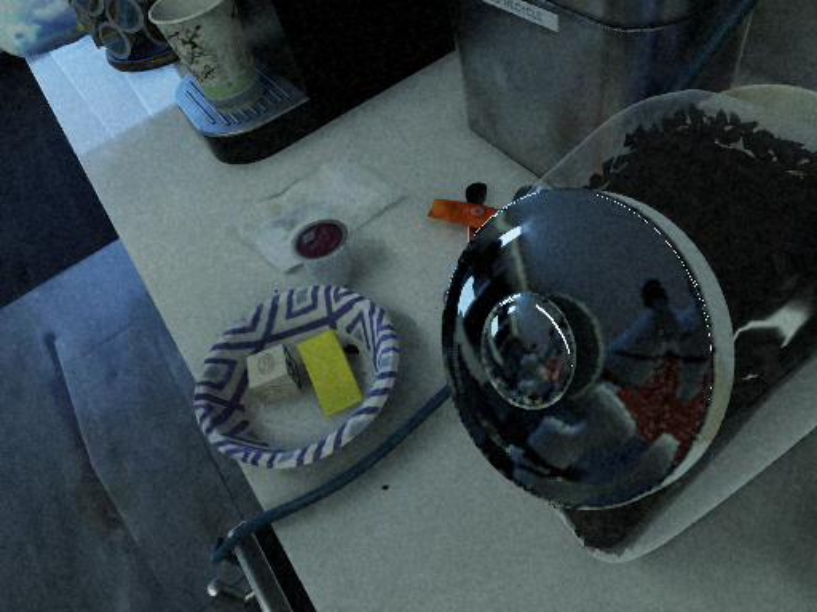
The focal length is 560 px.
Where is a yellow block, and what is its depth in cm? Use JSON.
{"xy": [335, 394], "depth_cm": 41.3}
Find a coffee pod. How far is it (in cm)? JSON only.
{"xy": [319, 244], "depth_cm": 46.1}
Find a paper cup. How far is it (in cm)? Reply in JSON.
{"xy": [189, 34], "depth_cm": 54.7}
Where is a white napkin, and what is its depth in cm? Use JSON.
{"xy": [353, 185], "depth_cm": 56.5}
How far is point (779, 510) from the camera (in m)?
0.314
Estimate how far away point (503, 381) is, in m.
0.223
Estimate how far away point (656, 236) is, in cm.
19.1
